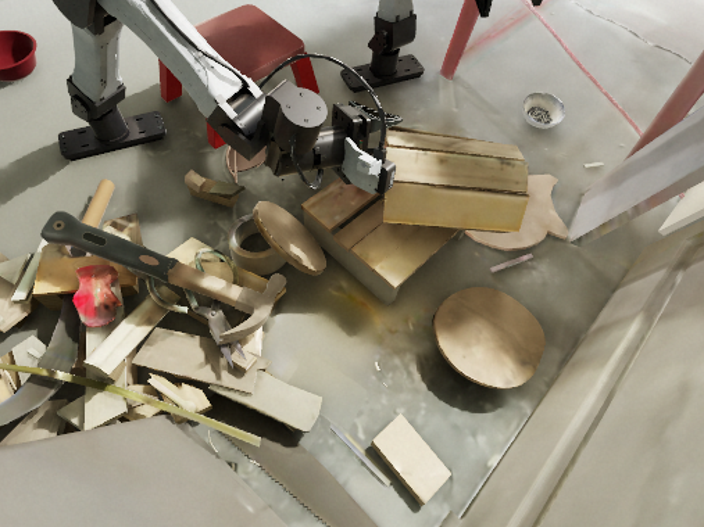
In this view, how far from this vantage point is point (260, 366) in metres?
0.642

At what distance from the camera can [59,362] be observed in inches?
24.01

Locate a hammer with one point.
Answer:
(63, 228)

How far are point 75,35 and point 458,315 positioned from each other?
720mm

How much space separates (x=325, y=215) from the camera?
2.417 ft

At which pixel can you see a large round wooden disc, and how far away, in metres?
(474, 333), 0.693 metres

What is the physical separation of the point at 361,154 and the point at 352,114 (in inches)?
2.52

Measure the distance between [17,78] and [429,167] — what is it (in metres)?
0.946

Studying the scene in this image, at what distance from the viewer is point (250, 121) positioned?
574 millimetres

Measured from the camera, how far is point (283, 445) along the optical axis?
0.622m

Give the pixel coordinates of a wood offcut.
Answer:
[181,362]

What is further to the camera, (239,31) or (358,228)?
(239,31)

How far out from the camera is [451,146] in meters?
0.665

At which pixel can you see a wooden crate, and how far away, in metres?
(382, 271), 0.689 metres

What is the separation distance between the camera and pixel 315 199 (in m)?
0.753

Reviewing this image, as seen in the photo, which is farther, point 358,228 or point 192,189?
point 192,189

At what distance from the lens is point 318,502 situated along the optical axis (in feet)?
1.933

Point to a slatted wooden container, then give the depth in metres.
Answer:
(445,169), 0.639 metres

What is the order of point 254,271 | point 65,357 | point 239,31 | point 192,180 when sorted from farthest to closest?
point 239,31, point 192,180, point 254,271, point 65,357

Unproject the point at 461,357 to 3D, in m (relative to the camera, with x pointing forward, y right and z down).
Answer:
(0.668, 0.169, 0.144)

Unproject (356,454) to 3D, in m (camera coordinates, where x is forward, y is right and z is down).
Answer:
(0.623, 0.006, 0.274)

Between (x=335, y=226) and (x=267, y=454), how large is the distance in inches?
14.35
